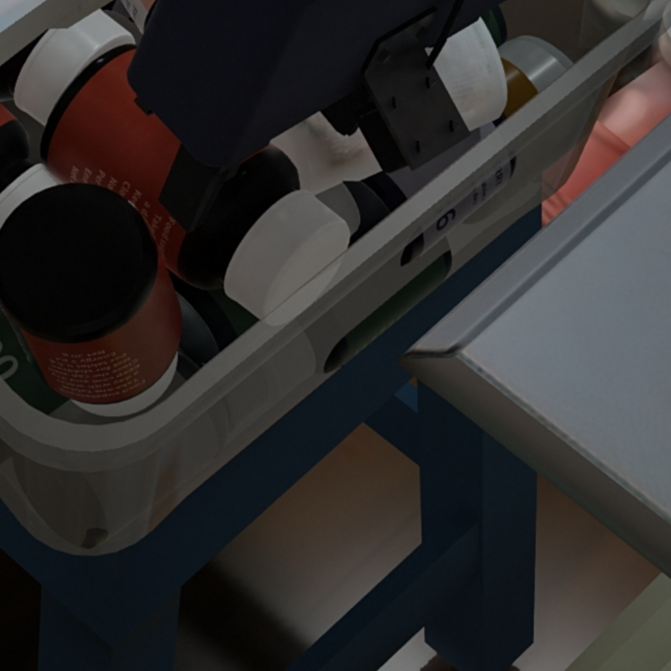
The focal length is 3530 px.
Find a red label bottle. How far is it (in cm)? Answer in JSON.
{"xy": [78, 339], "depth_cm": 122.2}
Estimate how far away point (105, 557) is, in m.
1.37
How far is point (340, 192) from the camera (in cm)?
133.3
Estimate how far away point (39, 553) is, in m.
1.41
